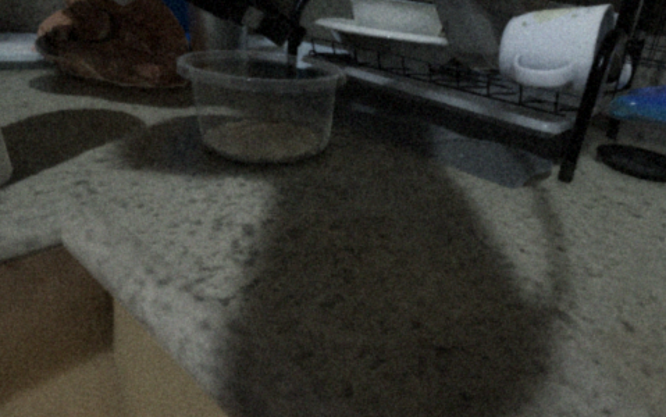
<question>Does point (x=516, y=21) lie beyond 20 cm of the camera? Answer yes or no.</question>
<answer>Yes.</answer>
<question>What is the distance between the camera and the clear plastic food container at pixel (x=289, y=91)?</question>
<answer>Around 33.1 cm.</answer>
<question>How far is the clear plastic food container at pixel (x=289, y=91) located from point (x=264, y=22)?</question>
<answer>Roughly 11.5 cm.</answer>
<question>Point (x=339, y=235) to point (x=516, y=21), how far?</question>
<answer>Roughly 30.2 cm in a straight line.</answer>
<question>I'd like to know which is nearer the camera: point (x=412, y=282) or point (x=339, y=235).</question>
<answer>Point (x=412, y=282), it seems.</answer>
